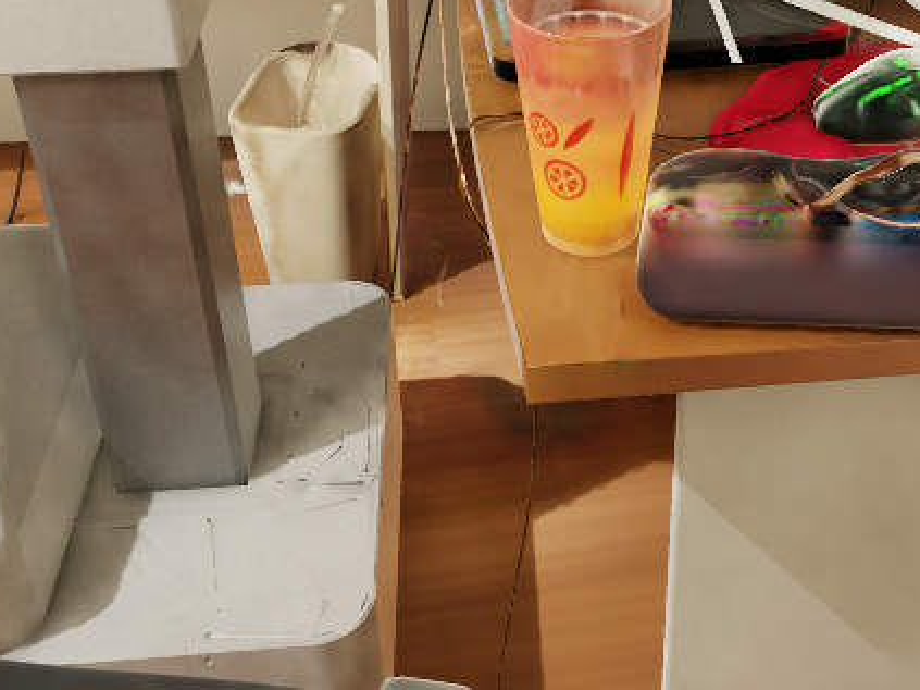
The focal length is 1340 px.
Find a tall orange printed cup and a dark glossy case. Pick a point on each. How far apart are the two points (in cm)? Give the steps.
Tall orange printed cup: pixel (597, 190), depth ≈ 71.8 cm
Dark glossy case: pixel (866, 216), depth ≈ 66.1 cm
Gap across the image ≈ 13.4 cm
Depth gap = 71.8 - 66.1 = 5.7 cm
Straight-line distance = √(gap across the image² + depth gap²) = √(13.4² + 5.7²) = 14.6 cm
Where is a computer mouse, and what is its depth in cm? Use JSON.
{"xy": [899, 90], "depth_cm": 84.3}
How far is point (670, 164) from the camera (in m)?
0.710
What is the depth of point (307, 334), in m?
1.449
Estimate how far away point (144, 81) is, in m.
1.032
